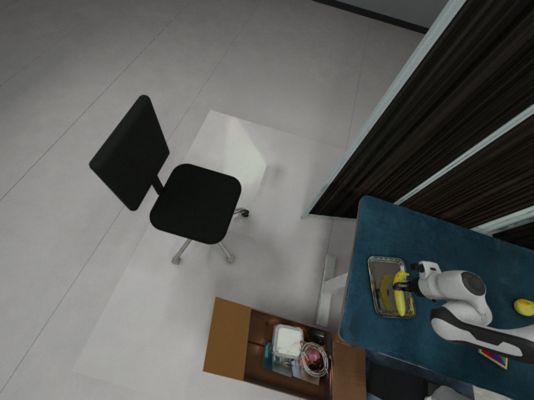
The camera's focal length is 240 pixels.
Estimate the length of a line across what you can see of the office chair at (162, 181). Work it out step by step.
Physical span ≈ 72.6 cm
Endpoints: (111, 133), (223, 238)
Span in pixels = √((223 - 111)² + (238 - 133)²) = 154 px
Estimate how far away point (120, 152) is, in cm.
98.0
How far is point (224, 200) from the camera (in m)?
1.443
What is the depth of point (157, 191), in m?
1.405
